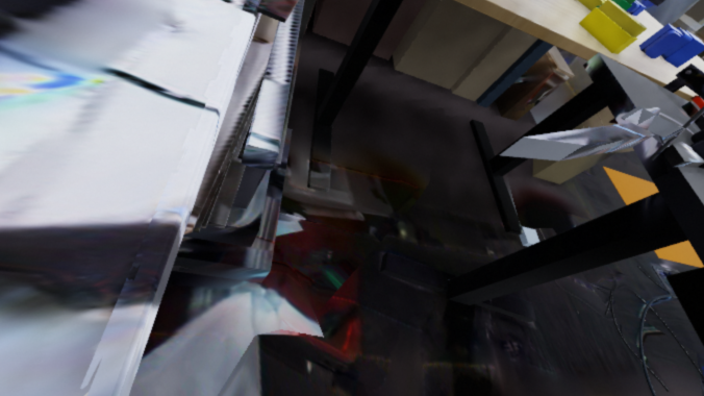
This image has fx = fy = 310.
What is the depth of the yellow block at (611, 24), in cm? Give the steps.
Actual size ≈ 10.0 cm
Edges: (593, 8), (632, 43)
Apparent size = sqrt((632 - 593)^2 + (43 - 8)^2) = 52 px
Depth = focal length * actual size / apparent size = 310 * 10.0 / 52 = 59.6 cm
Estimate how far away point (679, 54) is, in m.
0.772
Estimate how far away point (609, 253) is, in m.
0.677
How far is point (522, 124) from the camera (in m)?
1.975
